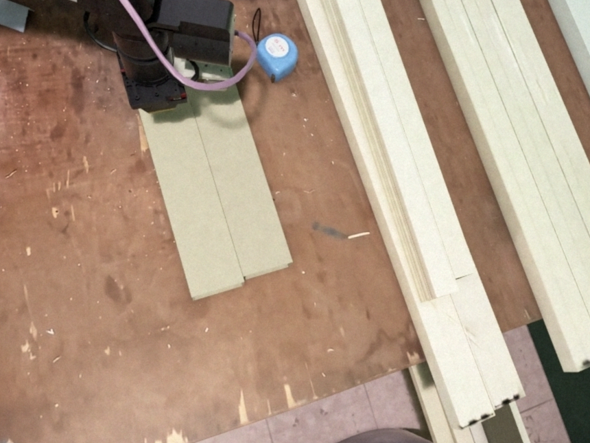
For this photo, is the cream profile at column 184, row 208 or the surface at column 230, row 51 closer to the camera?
the surface at column 230, row 51
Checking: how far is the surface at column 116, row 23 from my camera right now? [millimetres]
520 mm
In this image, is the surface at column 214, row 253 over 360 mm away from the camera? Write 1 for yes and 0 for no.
1
